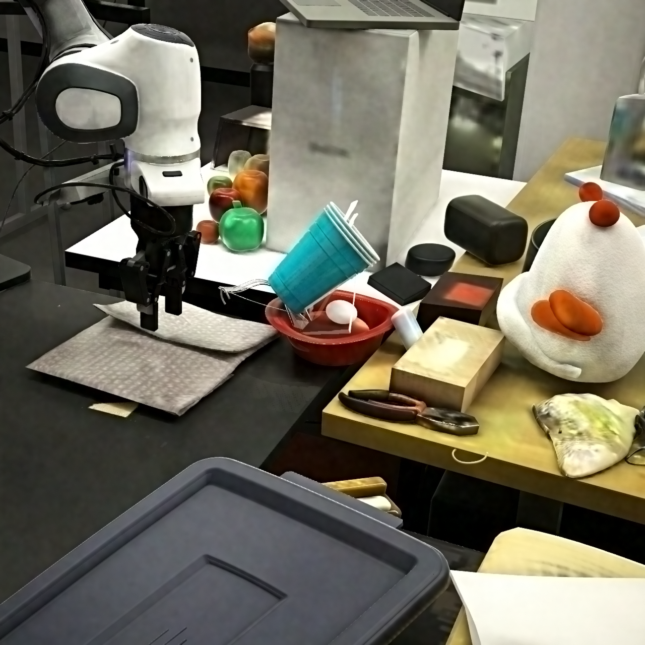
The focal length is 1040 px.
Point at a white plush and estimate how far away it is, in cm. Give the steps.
Position in the image: (584, 312)
Edge pixels: (538, 367), (639, 234)
Size in pixels = √((639 - 538)² + (367 - 234)²) = 167 px
Actual size ≈ 19.0 cm
Depth = focal length · actual size / size in pixels = 1040 · 19.0 / 167 = 118.3 cm
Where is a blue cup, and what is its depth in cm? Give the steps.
Position in the image: (338, 261)
Edge pixels: (270, 286), (357, 230)
Size in pixels = √((357 - 270)² + (286 - 230)²) = 103 px
Actual size ≈ 13.3 cm
Depth = focal length · actual size / size in pixels = 1040 · 13.3 / 103 = 134.3 cm
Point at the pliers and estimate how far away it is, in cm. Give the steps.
Position in the image: (360, 399)
Edge pixels: (338, 394), (479, 425)
Size in pixels = √((479 - 338)² + (425 - 394)²) = 144 px
Actual size ≈ 16.1 cm
Depth = focal length · actual size / size in pixels = 1040 · 16.1 / 144 = 116.3 cm
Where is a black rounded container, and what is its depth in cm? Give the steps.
Position in the image: (498, 238)
Edge pixels: (445, 209), (524, 250)
Size in pixels = √((524 - 445)² + (250 - 209)²) = 89 px
Actual size ≈ 13.9 cm
Depth = focal length · actual size / size in pixels = 1040 · 13.9 / 89 = 162.4 cm
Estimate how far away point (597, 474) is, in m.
1.07
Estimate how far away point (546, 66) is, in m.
2.22
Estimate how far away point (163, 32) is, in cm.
113.9
